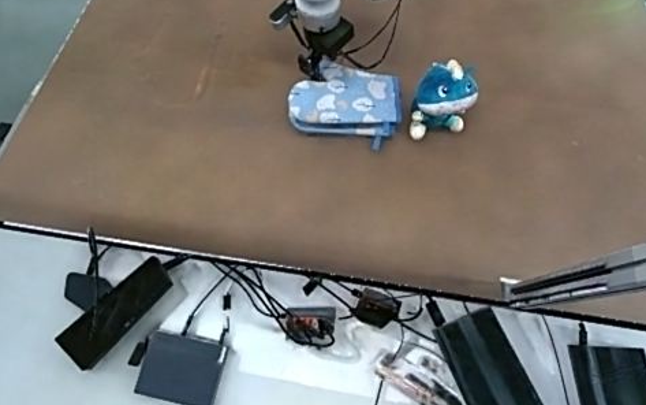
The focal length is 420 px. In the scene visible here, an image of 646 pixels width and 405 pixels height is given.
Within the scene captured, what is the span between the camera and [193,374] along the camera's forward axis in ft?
2.901

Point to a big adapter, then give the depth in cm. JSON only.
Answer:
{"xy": [118, 311], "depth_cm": 90.2}

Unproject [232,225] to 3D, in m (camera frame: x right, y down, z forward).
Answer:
(-0.185, 0.034, 0.976)

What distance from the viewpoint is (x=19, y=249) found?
3.258 ft

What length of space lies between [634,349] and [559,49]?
770 millimetres

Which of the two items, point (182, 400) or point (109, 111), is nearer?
point (182, 400)

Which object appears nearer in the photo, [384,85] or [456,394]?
[456,394]

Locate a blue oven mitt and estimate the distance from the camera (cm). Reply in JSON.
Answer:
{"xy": [310, 101], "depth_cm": 97.8}

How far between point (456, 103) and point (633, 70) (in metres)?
0.630

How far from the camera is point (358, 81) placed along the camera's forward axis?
992 millimetres

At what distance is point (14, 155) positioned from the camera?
1038mm

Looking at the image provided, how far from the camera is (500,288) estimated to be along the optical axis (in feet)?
3.006

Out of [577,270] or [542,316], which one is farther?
[542,316]

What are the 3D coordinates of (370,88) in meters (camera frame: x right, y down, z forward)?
(0.127, -0.290, 0.984)

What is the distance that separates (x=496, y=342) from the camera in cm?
85.0

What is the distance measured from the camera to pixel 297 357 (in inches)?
35.95

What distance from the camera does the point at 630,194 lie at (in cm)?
95.6

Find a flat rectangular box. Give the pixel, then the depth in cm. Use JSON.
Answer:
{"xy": [195, 360], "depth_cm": 89.0}

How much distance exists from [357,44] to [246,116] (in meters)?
0.359

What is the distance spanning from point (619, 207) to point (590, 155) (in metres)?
0.142

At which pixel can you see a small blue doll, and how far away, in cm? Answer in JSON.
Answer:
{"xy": [454, 90], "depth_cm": 85.5}
